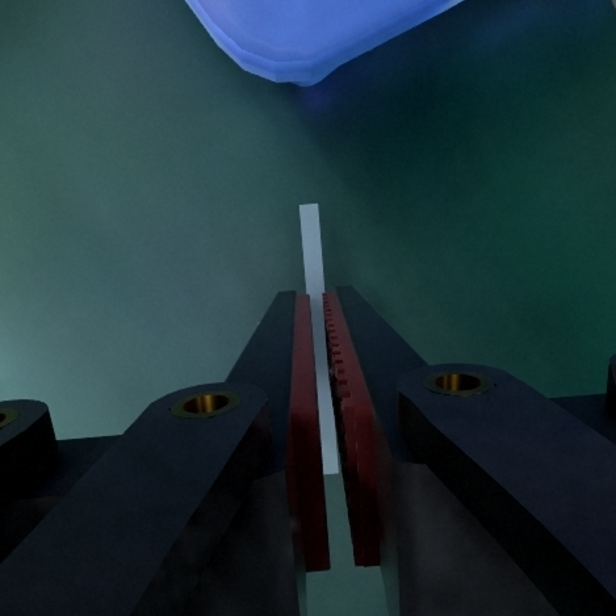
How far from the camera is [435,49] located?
0.472 feet

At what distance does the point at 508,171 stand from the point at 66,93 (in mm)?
123

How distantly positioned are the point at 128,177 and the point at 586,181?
129 mm

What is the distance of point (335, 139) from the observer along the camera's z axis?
147 millimetres

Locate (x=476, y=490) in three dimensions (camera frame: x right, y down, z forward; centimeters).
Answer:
(1.1, 1.2, 3.2)

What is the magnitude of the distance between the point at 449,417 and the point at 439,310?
118 mm

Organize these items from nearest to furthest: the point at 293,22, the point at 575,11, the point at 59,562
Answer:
the point at 59,562 → the point at 293,22 → the point at 575,11

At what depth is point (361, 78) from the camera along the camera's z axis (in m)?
0.145

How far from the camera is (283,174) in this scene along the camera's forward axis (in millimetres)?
148

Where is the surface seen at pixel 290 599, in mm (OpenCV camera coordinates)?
(-1, 26, 44)

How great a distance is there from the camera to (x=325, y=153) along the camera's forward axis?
147 mm

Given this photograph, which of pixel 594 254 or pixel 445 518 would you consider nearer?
pixel 445 518

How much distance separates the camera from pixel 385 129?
0.146 metres

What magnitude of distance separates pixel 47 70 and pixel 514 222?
134 mm

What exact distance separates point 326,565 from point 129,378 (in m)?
0.111

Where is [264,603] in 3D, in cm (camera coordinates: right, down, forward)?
(-0.4, 2.6, 4.3)

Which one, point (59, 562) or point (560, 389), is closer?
point (59, 562)

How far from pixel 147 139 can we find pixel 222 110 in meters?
0.022

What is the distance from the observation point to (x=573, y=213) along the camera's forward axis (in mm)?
149

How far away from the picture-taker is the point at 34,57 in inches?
5.68

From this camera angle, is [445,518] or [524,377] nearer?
[445,518]

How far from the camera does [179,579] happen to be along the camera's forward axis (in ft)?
0.087

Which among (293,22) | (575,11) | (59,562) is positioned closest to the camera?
(59,562)
